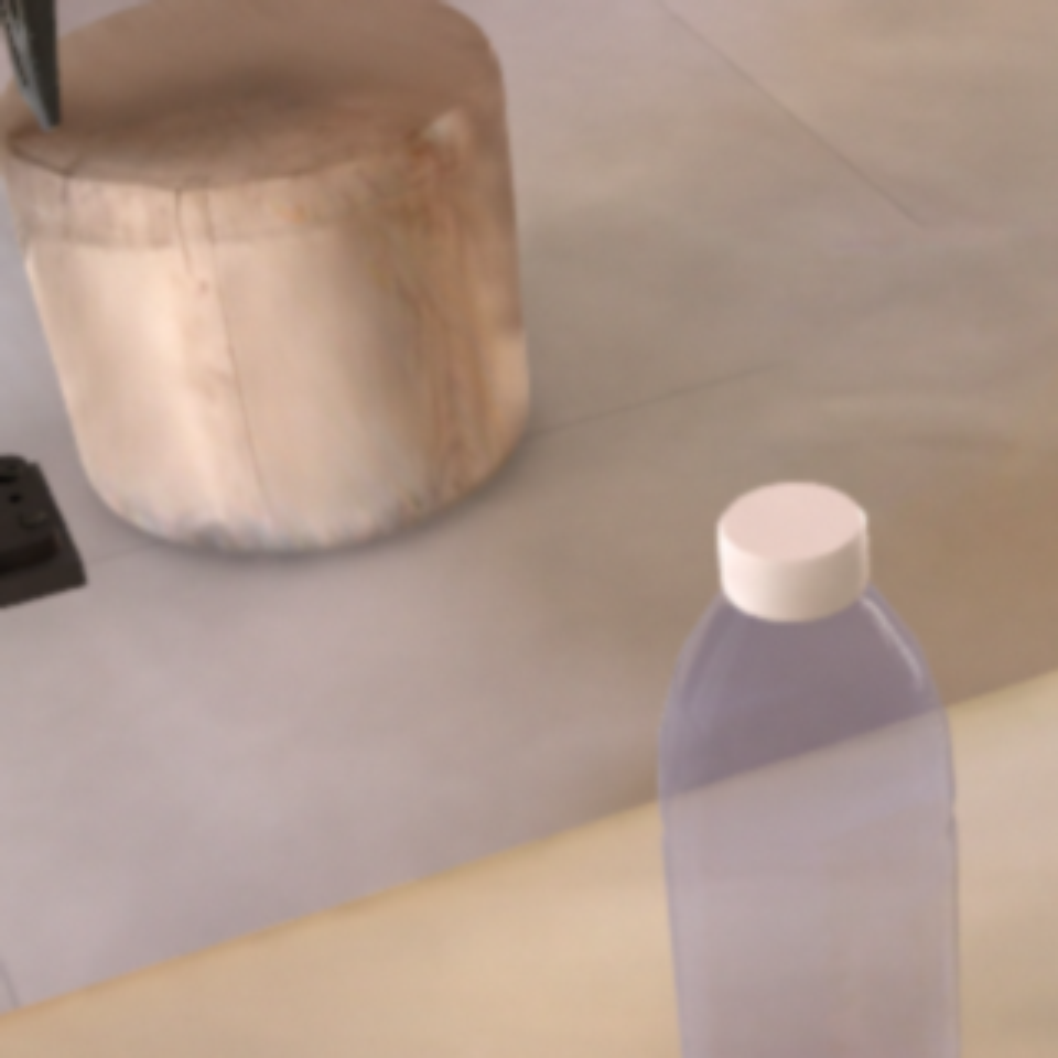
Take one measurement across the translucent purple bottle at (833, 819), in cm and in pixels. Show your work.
True size ≈ 6.2 cm
Opposite edges: (661, 822), (954, 817)
Size in the image = √((954 - 661)² + (822 - 817)²) = 293 px
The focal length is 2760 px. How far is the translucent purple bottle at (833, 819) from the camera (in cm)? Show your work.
Distance from the camera = focal length × true size / size in the image = 2760 × 6.2 / 293 = 58.4 cm
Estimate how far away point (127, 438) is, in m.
1.716
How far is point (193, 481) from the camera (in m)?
1.713
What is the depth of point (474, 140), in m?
1.683
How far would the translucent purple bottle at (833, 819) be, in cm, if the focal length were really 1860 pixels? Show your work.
Distance from the camera = focal length × true size / size in the image = 1860 × 6.2 / 293 = 39.4 cm
